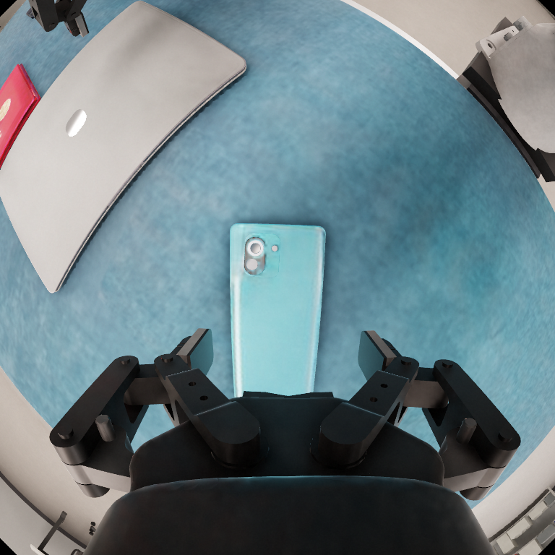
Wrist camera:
**Question:** TCP to the silver laptop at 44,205, side/vertical/depth components? Tell me briefly.
**Answer:** Should be 25.5 cm left, 10.5 cm up and 5.7 cm forward.

**Question:** So is the point at 201,234 left of the fingers, or right of them? Tell me briefly.
**Answer:** Left for the point at 201,234.

**Question:** Figure out the three-component gripper-frame offset to the point at 445,235. Answer in a sentence.
**Answer:** It needs 14.7 cm right, 6.6 cm up and 6.9 cm forward.

**Question:** How far in front of the end effector tip, along its axis, is the light blue smartphone? Tell me briefly.
**Answer:** 6.0 cm in the pointing direction.

**Question:** Give me the range from the camera to the point at 201,234. Tell me briefly.
**Answer:** About 21.1 cm from the camera.

